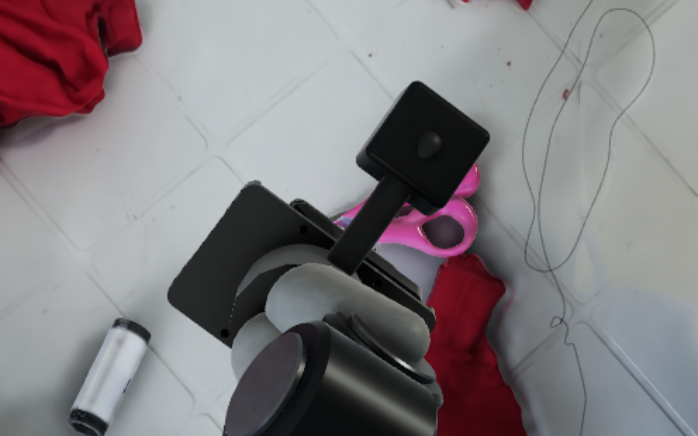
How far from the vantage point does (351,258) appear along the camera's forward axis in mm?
1072

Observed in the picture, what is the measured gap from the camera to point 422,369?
998mm

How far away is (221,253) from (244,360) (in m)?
0.08

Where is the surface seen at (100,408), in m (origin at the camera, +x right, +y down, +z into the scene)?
(-0.119, 0.091, 1.221)

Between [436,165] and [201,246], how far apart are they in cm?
10.8

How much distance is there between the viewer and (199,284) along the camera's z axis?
1101mm

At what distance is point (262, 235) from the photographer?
1.10 meters

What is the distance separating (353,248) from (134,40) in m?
0.27

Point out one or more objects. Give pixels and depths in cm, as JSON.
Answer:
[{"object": "white thread spool", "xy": [113, 356], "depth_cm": 123.2}]

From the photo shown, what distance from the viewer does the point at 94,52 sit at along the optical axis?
4.164 feet

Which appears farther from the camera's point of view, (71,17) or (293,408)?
(71,17)

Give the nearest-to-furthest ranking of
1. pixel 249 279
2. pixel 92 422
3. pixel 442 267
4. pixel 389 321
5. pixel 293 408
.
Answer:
pixel 293 408 → pixel 389 321 → pixel 249 279 → pixel 92 422 → pixel 442 267

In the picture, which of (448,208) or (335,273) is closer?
(335,273)

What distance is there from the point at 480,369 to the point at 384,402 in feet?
1.26

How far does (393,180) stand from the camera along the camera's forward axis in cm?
107.5

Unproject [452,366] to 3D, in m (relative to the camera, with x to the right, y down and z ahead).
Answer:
(0.053, 0.076, 1.301)

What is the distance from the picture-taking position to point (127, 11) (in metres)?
1.30

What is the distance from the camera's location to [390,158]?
1072mm
